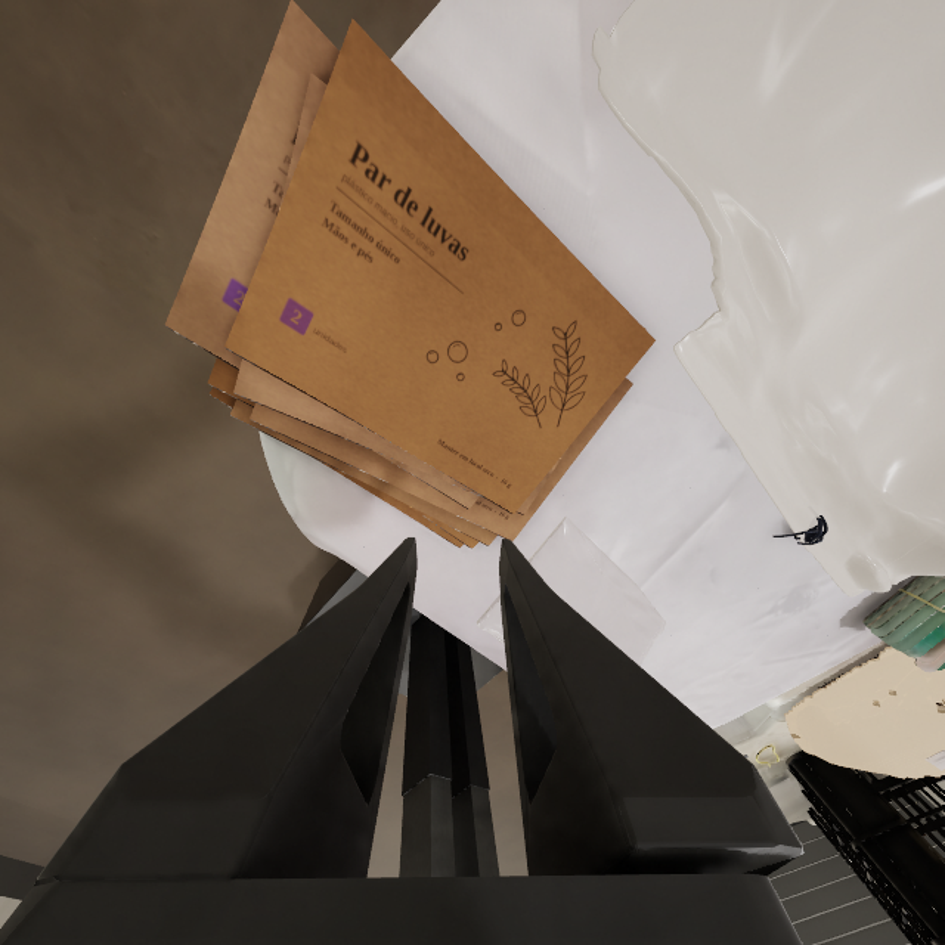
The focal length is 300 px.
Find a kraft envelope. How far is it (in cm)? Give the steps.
Pixel: (386, 299)
Edges: (321, 402), (503, 181)
Apparent size = sqrt((503 - 321)**2 + (402 - 181)**2) = 286 px
Real size ~ 12.7 cm
Depth = focal length * real size / apparent size = 300 * 12.7 / 286 = 13.3 cm
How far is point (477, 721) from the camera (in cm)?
66.4
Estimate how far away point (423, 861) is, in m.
0.439
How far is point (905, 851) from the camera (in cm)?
37.8
